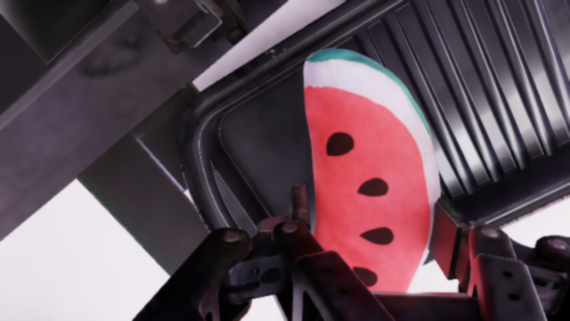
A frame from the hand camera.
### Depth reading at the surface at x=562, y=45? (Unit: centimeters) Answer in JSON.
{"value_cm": 20.5}

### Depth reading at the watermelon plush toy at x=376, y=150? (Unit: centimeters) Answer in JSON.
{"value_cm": 13.7}

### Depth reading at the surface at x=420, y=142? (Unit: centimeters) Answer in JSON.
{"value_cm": 14.0}

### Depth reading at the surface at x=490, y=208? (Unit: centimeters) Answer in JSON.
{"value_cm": 21.2}

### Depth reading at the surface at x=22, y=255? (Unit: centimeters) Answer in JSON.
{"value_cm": 25.8}

